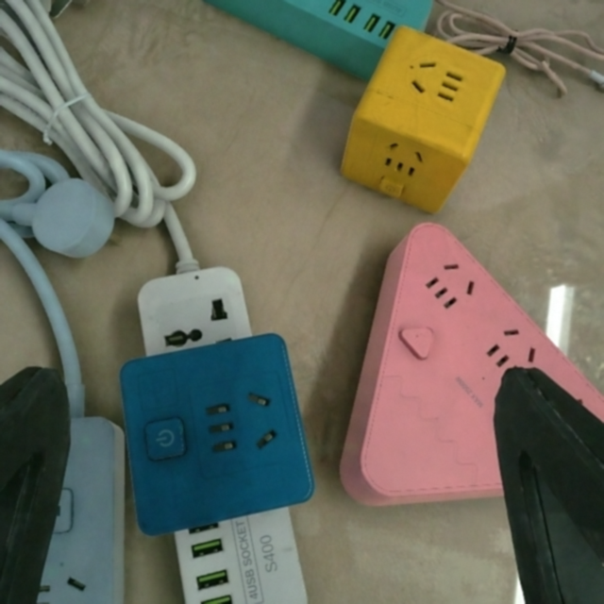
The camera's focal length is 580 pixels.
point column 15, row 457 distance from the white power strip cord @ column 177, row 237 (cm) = 22.1
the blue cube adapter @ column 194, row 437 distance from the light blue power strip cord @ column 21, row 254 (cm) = 15.0
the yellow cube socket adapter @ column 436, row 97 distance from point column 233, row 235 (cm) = 12.5
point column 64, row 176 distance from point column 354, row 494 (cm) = 21.5
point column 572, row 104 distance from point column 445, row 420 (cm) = 22.4
